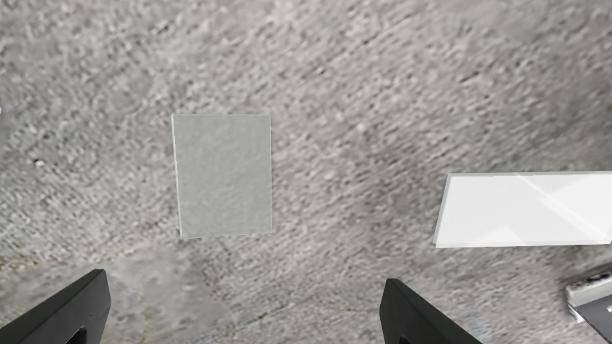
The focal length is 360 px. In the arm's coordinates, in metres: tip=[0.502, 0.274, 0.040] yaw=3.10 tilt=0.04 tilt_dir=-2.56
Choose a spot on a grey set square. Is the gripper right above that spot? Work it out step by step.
Grey set square: at (607, 292)
Going straight down, the gripper lands at: (247, 211)
Gap right in the picture ≈ 0.166 m
Gap up in the picture ≈ -0.040 m
Picture right, in the arm's axes = (cos(yaw), sin(yaw)) = (cos(3.10), sin(3.10)) = (-0.999, 0.042)
Picture up, in the arm's axes = (-sin(yaw), cos(yaw)) = (-0.042, -0.999)
Move = gap right × picture right + gap up × picture up = 0.166 × (-0.999, 0.042) + (-0.040) × (-0.042, -0.999) = (-0.164, 0.047) m
Goal = tip + move = (0.502, 0.274) + (-0.164, 0.047) = (0.338, 0.321) m
Length of the move = √((-0.164)² + 0.047²) = 0.171 m
Lined up (within 0.02 m)? 0.171 ≥ 0.02, so no
